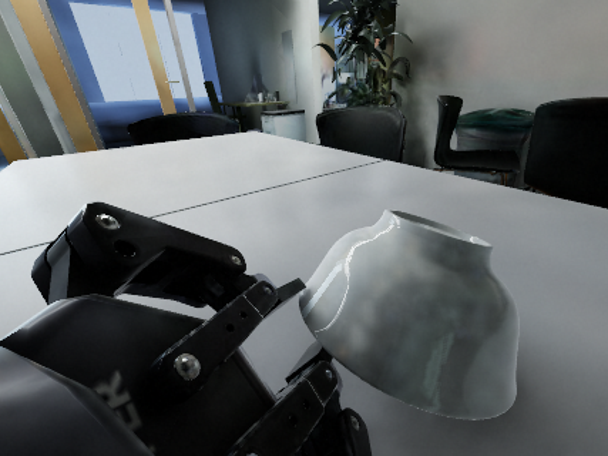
Input: Would you say the white bowl at (376, 297) lies more than 200 millimetres from where the camera is? Yes or no?
Output: No.
Input: How far is the chair at (507, 161) from the surface at (7, 358)?
Output: Straight line: 1975 millimetres.
Input: I want to know how far the surface at (489, 171) is from the camera.
Output: Estimated at 1352 millimetres.
Input: depth check: the surface at (7, 358) beyond the chair at (507, 161)? Yes or no?
Output: No.
Input: What's the camera depth reading for the surface at (348, 285)?
Output: It's 128 millimetres away.
Input: In this image, which is closer: the surface at (121, 211) or the surface at (53, 180)?
Output: The surface at (121, 211) is the nearer one.
Input: How far from the camera would you say the surface at (251, 175) is?
Output: Close to 581 millimetres.
Input: Give the depth of the surface at (355, 156) relative to the camera.
Output: About 688 millimetres.
